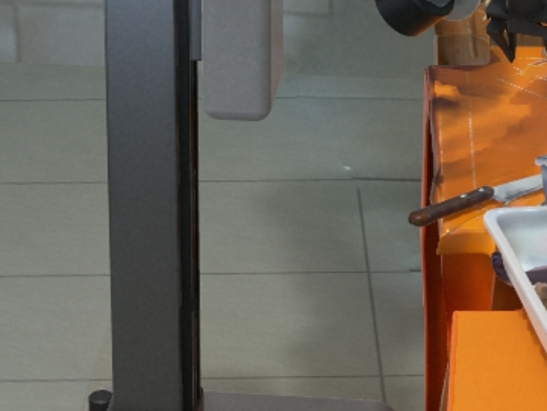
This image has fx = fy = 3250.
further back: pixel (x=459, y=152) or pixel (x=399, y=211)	pixel (x=399, y=211)
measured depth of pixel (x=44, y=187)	5.98 meters
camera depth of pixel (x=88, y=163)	6.08 meters
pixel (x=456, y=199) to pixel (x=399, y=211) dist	1.69 meters
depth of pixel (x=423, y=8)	4.07 meters
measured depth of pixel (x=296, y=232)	5.81 meters
